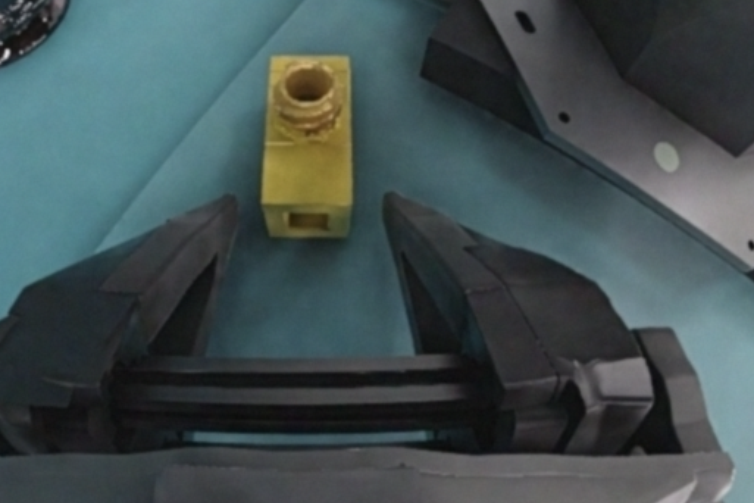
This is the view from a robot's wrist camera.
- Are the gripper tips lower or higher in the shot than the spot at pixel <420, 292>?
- In the shot, the gripper tips appear higher than the spot at pixel <420, 292>.
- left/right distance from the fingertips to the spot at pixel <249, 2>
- 2.7 centimeters left or so.
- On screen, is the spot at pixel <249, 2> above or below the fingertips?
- The spot at pixel <249, 2> appears above the fingertips in the photo.
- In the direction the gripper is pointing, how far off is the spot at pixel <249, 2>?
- 9.9 centimeters along the approach axis.
